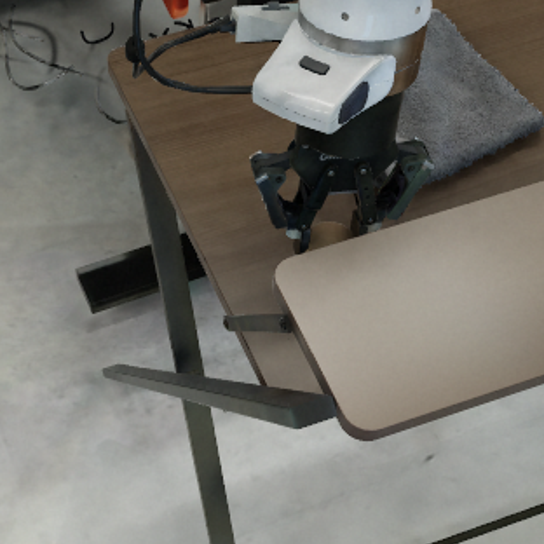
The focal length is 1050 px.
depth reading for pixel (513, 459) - 162 cm
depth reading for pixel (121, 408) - 162 cm
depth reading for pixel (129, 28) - 215 cm
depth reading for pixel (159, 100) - 103 cm
